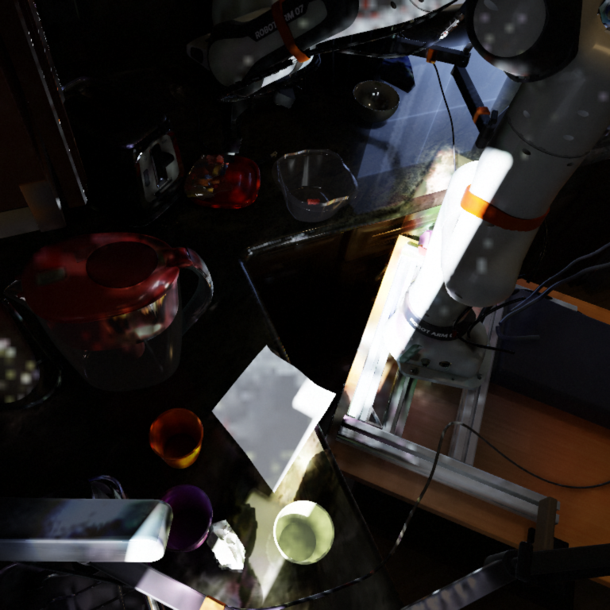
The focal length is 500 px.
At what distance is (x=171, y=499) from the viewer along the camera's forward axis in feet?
2.33

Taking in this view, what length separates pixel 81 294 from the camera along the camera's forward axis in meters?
0.64

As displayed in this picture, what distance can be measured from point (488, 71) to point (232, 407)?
129.1 centimetres

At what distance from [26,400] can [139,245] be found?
1.147ft

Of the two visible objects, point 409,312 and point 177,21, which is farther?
point 177,21

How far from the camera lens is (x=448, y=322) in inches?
35.05

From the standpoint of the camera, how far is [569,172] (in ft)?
2.00

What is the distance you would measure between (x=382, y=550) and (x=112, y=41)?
5.388 ft

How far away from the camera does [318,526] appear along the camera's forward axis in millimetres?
736

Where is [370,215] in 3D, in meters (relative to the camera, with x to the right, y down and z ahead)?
(0.148, -0.202, 1.138)

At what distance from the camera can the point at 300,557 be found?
0.74 m

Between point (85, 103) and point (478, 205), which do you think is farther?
point (85, 103)

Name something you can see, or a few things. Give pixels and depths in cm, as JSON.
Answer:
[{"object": "white paper", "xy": [264, 408], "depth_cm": 85.7}, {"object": "red water filter pitcher", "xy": [143, 331], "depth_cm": 69.5}, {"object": "clear container", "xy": [310, 176], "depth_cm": 114.0}]

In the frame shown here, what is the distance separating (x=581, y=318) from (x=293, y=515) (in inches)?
30.15

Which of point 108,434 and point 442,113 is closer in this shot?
point 108,434

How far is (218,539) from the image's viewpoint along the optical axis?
0.70 metres

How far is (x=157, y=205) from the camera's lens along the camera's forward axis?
102.7cm

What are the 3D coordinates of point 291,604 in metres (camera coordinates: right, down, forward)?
(-0.014, 0.291, 0.490)
